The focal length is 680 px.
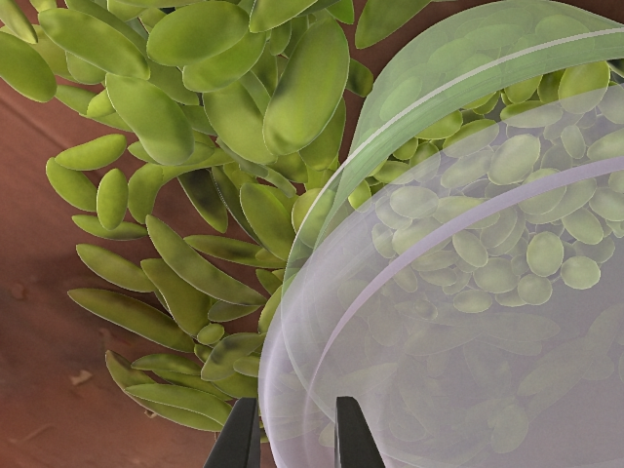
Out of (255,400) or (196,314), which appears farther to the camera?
(196,314)

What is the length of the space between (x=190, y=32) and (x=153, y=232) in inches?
2.93

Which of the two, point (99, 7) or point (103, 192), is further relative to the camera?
point (103, 192)

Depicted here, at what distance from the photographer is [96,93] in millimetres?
177

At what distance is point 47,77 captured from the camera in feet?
0.443

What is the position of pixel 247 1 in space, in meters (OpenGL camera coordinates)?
(-0.013, 0.046, -0.135)

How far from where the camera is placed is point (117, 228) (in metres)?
0.204

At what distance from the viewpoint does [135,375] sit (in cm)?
24.0

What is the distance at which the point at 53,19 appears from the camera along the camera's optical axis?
0.123 meters

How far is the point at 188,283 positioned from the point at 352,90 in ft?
0.249

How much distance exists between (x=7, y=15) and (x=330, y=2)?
0.074 m

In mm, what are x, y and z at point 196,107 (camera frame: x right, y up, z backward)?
(-25, 28, -149)

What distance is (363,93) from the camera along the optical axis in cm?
16.9

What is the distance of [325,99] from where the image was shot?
0.143 m

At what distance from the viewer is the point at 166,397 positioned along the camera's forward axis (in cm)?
23.3

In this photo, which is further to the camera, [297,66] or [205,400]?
[205,400]
